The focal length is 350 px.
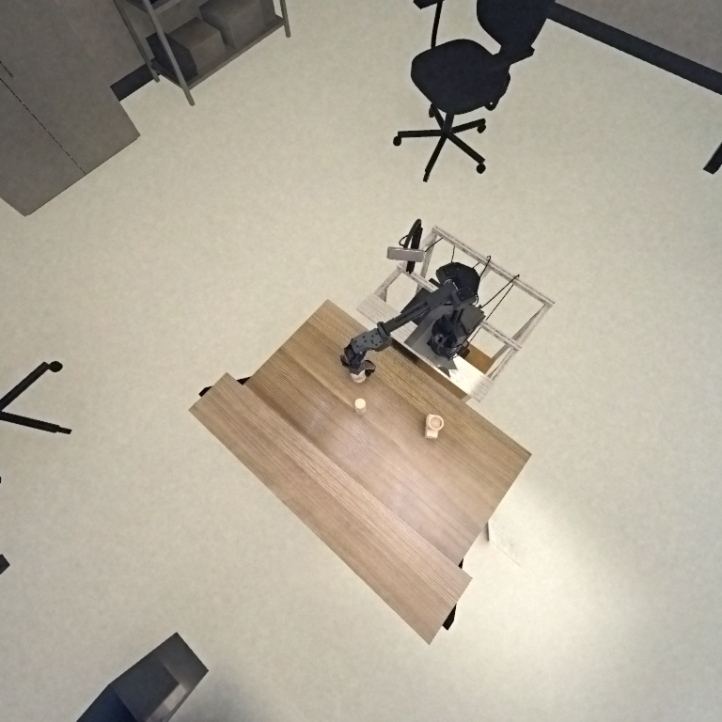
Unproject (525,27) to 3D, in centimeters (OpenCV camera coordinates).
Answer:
(81.2, -164.0, 173.8)

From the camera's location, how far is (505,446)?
1.03 meters

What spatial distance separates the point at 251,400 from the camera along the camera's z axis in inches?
37.46

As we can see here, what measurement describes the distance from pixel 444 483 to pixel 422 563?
0.24 m

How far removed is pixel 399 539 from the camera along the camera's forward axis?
0.84 m

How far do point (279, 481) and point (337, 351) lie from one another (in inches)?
17.38

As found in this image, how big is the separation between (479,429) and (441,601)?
45.9cm

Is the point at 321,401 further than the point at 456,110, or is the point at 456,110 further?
the point at 456,110

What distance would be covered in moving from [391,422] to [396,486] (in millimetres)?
181

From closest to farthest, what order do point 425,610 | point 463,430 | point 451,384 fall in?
point 425,610, point 463,430, point 451,384

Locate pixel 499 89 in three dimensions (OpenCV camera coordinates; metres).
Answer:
(0.705, -1.378, 1.796)

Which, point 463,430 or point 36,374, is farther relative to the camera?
point 36,374

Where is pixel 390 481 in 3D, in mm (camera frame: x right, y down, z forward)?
(84, 344, 1006)

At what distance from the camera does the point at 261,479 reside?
884mm

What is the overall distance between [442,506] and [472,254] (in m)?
0.85

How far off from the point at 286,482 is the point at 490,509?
0.56m

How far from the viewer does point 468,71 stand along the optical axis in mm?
1938

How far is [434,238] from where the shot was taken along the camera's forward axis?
1.33 metres

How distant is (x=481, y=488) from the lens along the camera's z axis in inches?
39.27

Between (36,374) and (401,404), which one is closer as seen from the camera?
(401,404)

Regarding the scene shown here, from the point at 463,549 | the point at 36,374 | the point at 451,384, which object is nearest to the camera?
the point at 463,549

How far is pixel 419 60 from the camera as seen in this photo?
1.97 meters

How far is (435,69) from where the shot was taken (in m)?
1.95
